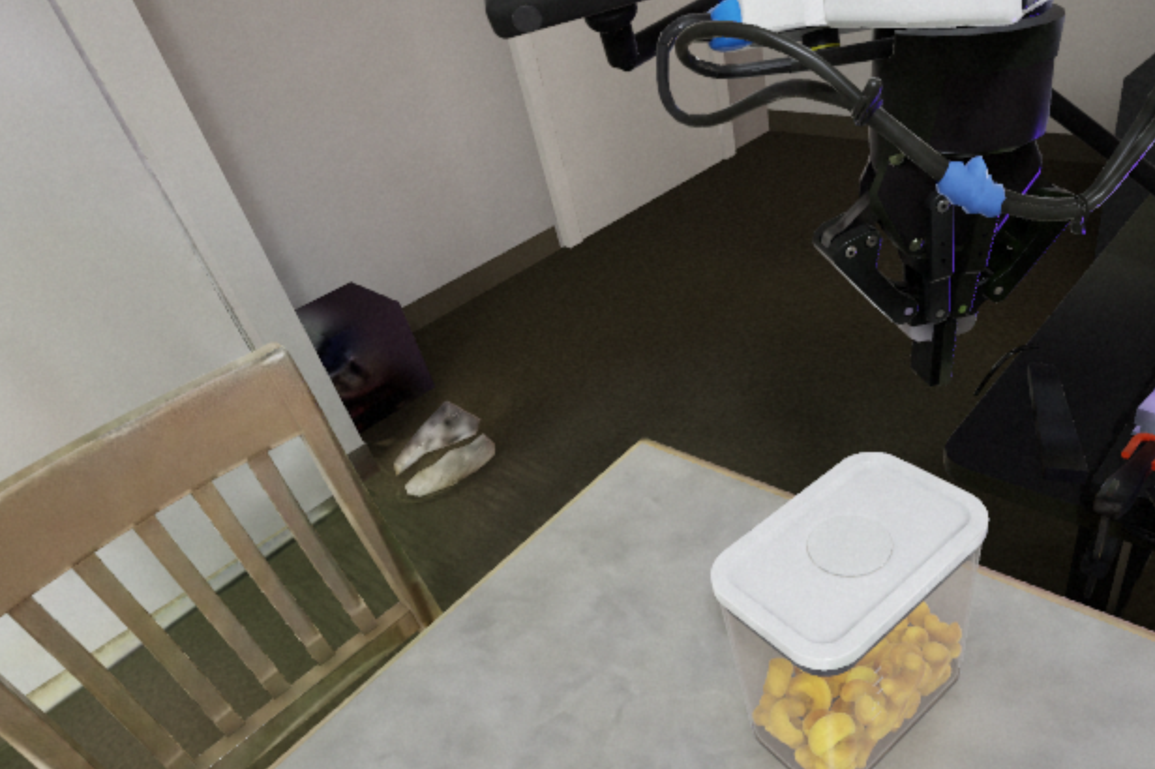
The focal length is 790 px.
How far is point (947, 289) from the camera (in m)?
0.381
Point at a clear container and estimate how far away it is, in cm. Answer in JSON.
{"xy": [801, 723], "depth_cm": 47.3}
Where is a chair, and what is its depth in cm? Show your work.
Position in the image: (205, 434)
Endpoints: (72, 441), (258, 757)
Size in pixels = sqrt((258 - 72)^2 + (757 - 441)^2) = 367 px
True size ≈ 42.1 cm
Depth = focal length * true size / size in pixels = 790 * 42.1 / 367 = 90.6 cm
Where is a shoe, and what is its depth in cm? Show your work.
Position in the image: (445, 473)
Endpoints: (410, 493), (492, 442)
Size in pixels = sqrt((492 - 410)^2 + (493 - 442)^2) = 97 px
True size ≈ 24.8 cm
Depth = focal length * true size / size in pixels = 790 * 24.8 / 97 = 202.0 cm
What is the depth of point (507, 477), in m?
2.089
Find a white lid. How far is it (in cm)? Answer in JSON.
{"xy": [863, 512], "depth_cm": 49.8}
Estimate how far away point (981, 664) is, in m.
0.578
